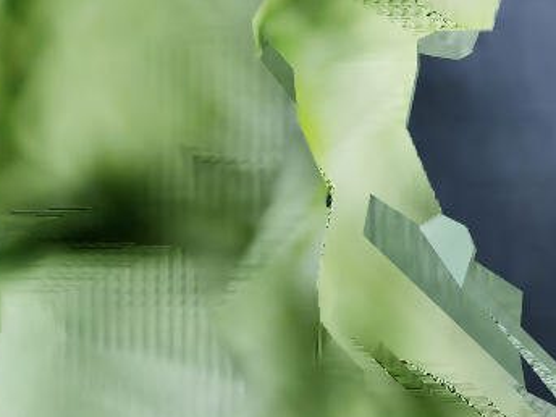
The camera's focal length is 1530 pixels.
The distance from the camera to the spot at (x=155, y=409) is 3.5 inches.
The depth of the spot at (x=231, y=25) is 3.6 inches.
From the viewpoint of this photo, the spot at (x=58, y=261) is 3.6 inches away.
